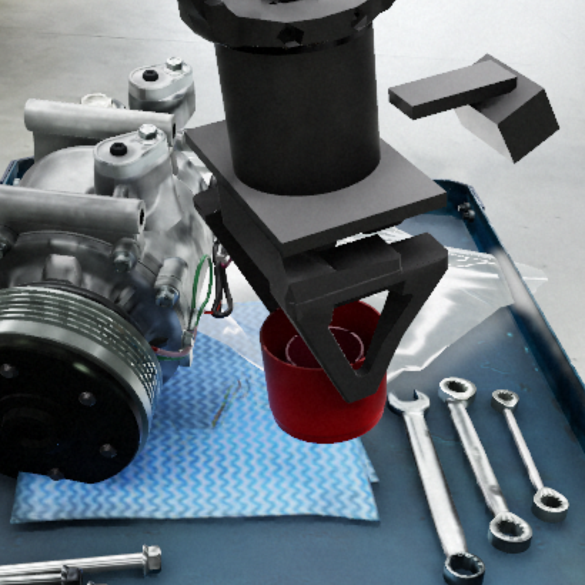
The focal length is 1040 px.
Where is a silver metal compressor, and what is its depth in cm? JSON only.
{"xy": [10, 377], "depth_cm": 47.0}
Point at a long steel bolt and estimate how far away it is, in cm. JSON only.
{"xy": [76, 582], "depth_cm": 46.0}
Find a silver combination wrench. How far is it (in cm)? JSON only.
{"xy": [463, 582], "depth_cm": 49.4}
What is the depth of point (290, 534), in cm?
52.3
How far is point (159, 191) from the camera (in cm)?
53.3
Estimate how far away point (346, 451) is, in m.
0.58
